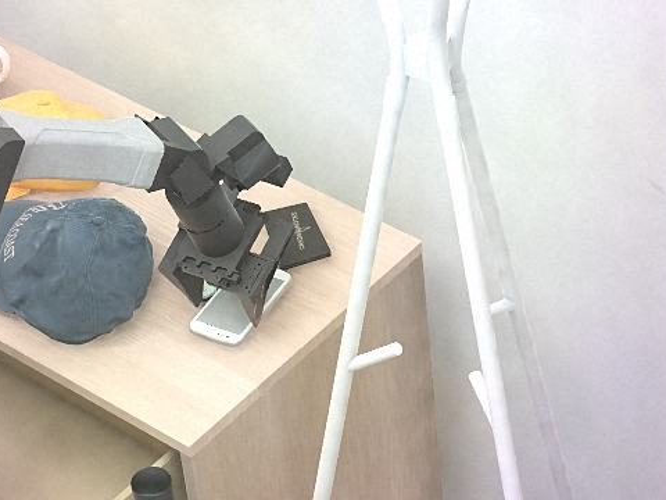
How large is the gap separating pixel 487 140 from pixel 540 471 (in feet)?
1.662

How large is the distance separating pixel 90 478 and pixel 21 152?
60.2cm

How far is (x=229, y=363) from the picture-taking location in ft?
10.395

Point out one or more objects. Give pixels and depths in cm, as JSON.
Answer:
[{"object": "dark blue cap", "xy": [96, 277], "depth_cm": 319.1}, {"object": "white coat rack", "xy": [450, 92], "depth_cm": 266.7}]

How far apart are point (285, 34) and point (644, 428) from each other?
62.1cm

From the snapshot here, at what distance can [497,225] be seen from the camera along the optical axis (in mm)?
2891

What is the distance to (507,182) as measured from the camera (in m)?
3.246

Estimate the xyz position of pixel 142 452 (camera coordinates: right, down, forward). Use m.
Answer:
(-0.221, 0.234, 3.331)

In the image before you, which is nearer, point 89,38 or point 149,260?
point 149,260

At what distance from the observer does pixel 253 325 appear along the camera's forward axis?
316.5 centimetres

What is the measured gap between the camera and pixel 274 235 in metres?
3.128

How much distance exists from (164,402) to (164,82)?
0.597 metres

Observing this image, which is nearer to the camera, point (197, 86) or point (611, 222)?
point (611, 222)

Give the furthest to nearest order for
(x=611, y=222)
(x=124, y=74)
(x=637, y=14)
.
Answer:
(x=124, y=74), (x=611, y=222), (x=637, y=14)

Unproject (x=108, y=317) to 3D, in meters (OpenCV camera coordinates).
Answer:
(-0.249, 0.075, 3.195)

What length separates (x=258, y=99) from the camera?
347.8 cm

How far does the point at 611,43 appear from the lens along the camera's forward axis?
2993mm

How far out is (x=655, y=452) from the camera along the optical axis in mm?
3352
